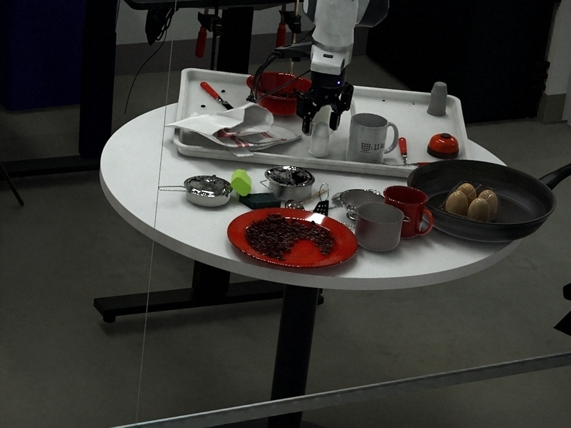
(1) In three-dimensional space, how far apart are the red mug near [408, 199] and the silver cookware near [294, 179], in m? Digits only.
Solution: 0.24
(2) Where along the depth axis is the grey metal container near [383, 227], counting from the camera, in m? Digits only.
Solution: 4.17
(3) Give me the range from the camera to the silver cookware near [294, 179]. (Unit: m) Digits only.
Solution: 4.38
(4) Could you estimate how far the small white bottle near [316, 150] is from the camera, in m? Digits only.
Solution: 4.58
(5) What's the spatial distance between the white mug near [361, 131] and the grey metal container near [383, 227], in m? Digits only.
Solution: 0.40
